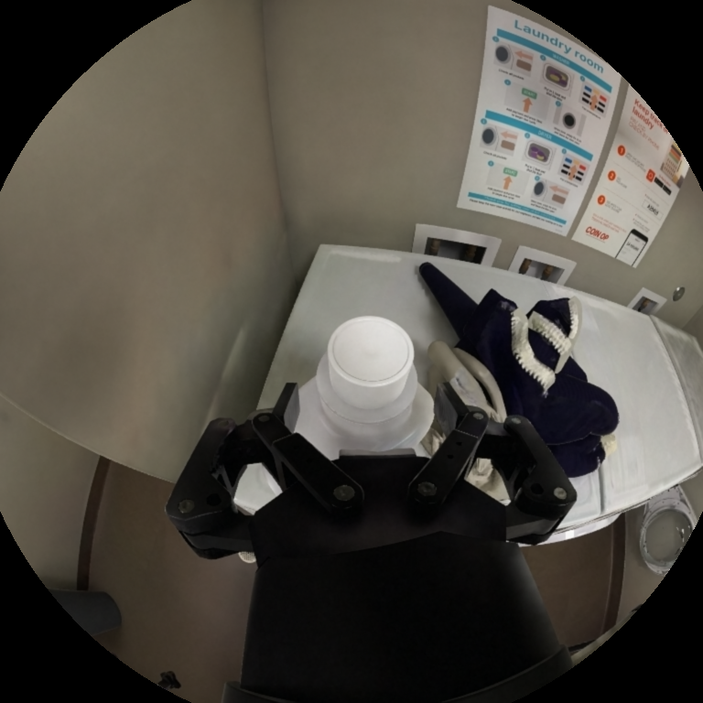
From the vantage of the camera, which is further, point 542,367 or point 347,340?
point 542,367

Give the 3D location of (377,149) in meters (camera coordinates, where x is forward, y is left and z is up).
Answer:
(0.535, -0.066, 0.509)

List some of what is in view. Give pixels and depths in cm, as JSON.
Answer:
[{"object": "navy garment", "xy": [576, 407], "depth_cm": 28.7}]

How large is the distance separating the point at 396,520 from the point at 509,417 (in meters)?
0.077

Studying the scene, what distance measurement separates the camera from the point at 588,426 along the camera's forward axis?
27.7 centimetres

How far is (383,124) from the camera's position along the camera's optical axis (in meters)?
0.477

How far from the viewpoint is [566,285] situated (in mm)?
771

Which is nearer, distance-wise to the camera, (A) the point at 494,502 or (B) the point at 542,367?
(A) the point at 494,502

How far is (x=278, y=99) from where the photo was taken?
1.390 feet

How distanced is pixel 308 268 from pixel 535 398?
794 millimetres

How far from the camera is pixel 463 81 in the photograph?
1.128 ft

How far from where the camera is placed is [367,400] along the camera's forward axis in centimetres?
13.8

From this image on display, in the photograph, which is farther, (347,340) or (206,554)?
(347,340)

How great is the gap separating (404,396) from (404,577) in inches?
4.80

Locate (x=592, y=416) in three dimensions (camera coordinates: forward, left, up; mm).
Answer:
(274, -361, -98)

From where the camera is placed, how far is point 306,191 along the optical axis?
0.652 m

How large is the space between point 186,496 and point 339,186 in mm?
757

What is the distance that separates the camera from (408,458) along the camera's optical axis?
9.4 centimetres
